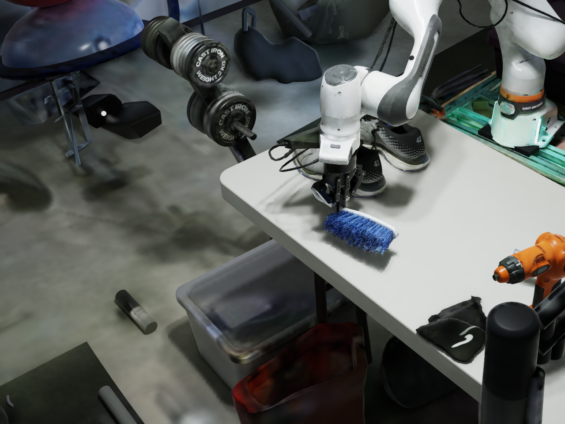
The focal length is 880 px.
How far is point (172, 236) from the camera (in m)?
3.455
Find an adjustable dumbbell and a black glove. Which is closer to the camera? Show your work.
Adjustable dumbbell: pixel (201, 53), depth ≈ 230.4 cm
Black glove: pixel (460, 345), depth ≈ 169.5 cm
Comparison: 169.5 < 230.4
Answer: black glove
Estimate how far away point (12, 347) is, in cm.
302.7
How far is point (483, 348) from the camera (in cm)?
170.9
